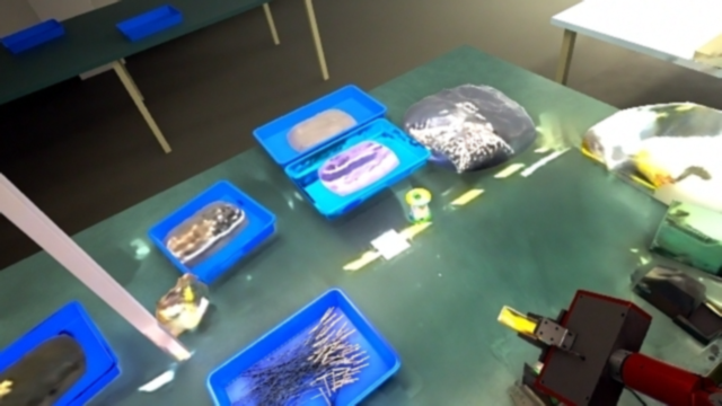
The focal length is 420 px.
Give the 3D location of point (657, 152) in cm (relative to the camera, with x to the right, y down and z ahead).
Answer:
(85.2, -14.4, 121.5)

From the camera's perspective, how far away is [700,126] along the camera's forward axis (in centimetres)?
120.7

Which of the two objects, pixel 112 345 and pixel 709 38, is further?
pixel 709 38

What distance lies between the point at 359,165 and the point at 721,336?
0.999 meters

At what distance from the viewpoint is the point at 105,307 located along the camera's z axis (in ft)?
3.905

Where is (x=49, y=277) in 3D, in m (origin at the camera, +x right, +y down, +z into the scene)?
(-0.964, 0.232, 1.306)

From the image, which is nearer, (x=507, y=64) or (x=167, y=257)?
(x=167, y=257)

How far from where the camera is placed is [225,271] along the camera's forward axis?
1214mm

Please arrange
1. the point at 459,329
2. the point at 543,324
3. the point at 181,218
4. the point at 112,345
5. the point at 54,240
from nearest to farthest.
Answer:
the point at 543,324, the point at 54,240, the point at 459,329, the point at 112,345, the point at 181,218

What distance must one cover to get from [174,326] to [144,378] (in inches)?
5.15

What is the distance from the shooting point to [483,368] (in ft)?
2.989

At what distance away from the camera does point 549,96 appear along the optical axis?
5.100 ft

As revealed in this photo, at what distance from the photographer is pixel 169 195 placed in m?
1.497

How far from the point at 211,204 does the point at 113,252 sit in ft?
1.102

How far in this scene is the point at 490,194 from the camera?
1.261 meters

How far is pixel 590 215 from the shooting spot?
1148 mm

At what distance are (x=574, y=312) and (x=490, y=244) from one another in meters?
0.554
